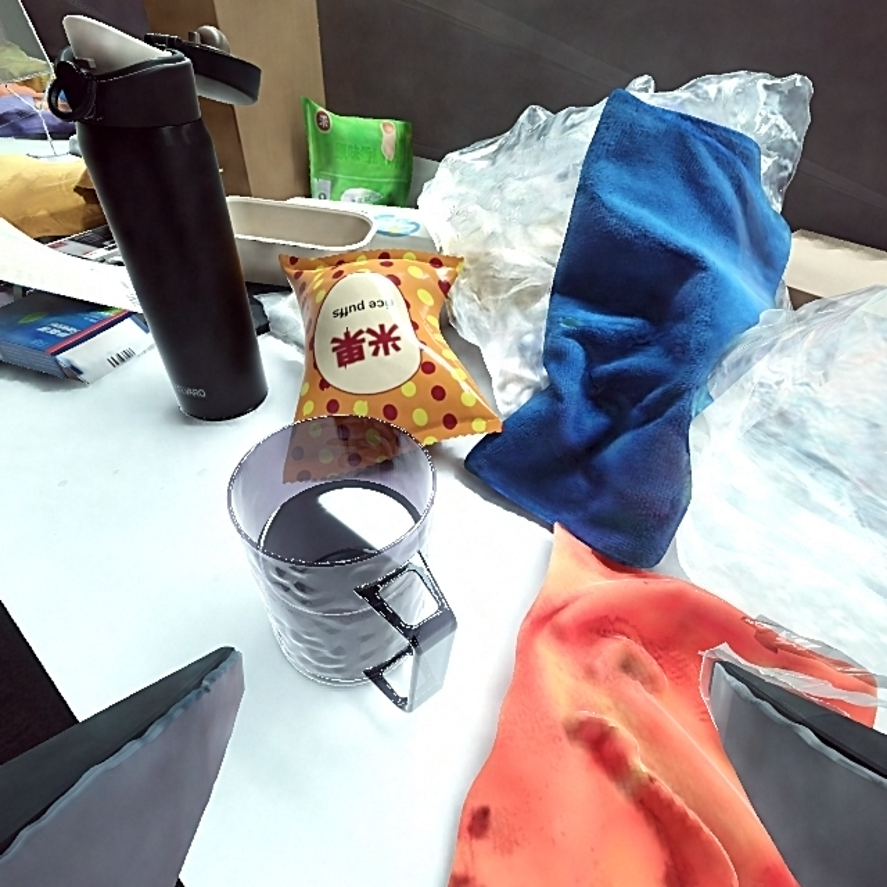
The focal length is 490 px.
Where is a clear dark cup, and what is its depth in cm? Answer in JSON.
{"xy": [361, 541], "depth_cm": 21.2}
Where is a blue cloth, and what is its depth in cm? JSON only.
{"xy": [628, 381], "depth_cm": 28.9}
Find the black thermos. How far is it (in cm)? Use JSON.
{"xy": [117, 112], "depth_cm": 22.9}
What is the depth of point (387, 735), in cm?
21.2
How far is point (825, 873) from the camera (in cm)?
6.4
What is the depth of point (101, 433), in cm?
33.9
